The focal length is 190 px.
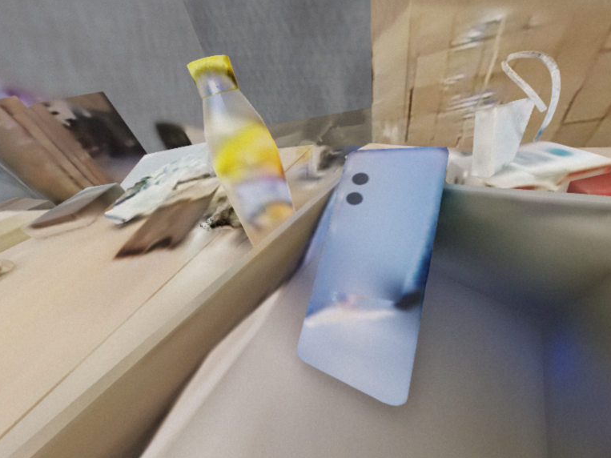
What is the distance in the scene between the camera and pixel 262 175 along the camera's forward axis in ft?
0.557

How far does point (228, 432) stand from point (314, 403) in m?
0.054

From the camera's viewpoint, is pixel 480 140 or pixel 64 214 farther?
pixel 64 214

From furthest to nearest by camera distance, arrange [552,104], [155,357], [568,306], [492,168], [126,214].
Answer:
[126,214] > [492,168] > [552,104] > [568,306] > [155,357]

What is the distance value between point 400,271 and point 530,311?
9.4 centimetres

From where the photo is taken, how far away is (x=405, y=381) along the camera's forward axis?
4.00 inches

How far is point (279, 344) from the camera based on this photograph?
5.87 inches

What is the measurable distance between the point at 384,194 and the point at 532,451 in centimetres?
14.5

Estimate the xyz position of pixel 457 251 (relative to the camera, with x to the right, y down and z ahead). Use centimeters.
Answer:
(11.6, 1.7, 14.6)

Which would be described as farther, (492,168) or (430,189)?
(492,168)

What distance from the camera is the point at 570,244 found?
0.100 m

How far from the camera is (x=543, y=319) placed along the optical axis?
124mm

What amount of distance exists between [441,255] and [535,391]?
8.5 cm

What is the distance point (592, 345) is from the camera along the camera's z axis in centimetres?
8.8

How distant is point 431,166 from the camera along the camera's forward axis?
0.431 ft

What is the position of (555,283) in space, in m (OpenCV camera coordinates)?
(0.145, 0.032, 0.112)

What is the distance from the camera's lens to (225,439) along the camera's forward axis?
11.4 centimetres

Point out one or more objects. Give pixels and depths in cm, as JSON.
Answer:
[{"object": "blue phone", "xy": [373, 295], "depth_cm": 12.1}, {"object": "rectangular block", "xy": [57, 218], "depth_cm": 43.0}, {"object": "yellow capped bottle", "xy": [249, 155], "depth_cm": 15.9}]
